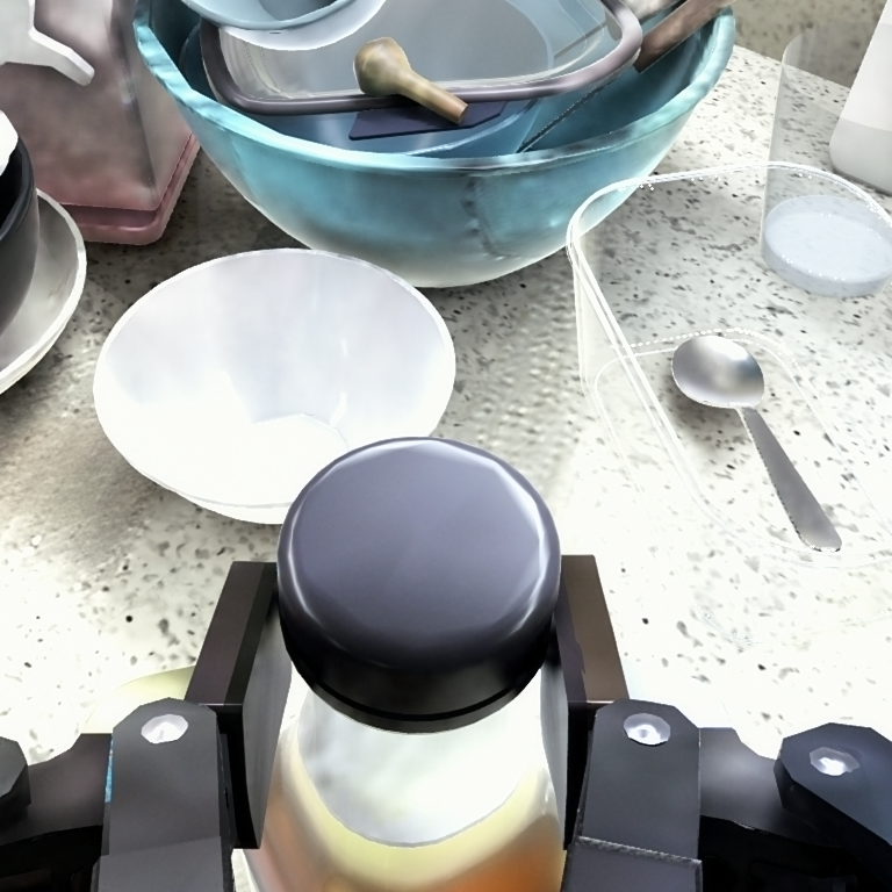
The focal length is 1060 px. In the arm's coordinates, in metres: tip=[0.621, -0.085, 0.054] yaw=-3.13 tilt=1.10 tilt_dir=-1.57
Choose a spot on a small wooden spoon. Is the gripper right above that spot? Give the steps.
Small wooden spoon: pixel (369, 66)
Where the gripper would land: (419, 701)
Error right in the image ≈ -0.025 m
Error up in the image ≈ 0.298 m
Image right, in the arm's axes = (cos(yaw), sin(yaw)) = (cos(-3.13), sin(-3.13)) = (-1.000, -0.012)
Image up, in the arm's axes = (-sin(yaw), cos(yaw)) = (0.012, -1.000)
Move = error right × image right + error up × image up = -0.025 × (-1.000, -0.012) + 0.298 × (0.012, -1.000) = (0.029, -0.298) m
Target = tip + move = (0.621, -0.085) + (0.029, -0.298) = (0.650, -0.383) m
Length of the move = √(0.029² + (-0.298)²) = 0.299 m
Lined up (within 0.02 m)? 0.299 ≥ 0.02, so no
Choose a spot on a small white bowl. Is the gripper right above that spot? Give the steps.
Small white bowl: pixel (251, 357)
Where the gripper would land: (419, 701)
Error right in the image ≈ -0.073 m
Error up in the image ≈ 0.228 m
Image right, in the arm's axes = (cos(yaw), sin(yaw)) = (cos(-3.13), sin(-3.13)) = (-1.000, -0.012)
Image up, in the arm's axes = (-sin(yaw), cos(yaw)) = (0.012, -1.000)
Move = error right × image right + error up × image up = -0.073 × (-1.000, -0.012) + 0.228 × (0.012, -1.000) = (0.076, -0.227) m
Target = tip + move = (0.621, -0.085) + (0.076, -0.227) = (0.697, -0.312) m
Length of the move = √(0.076² + (-0.227)²) = 0.239 m
Lined up (within 0.02 m)? 0.239 ≥ 0.02, so no
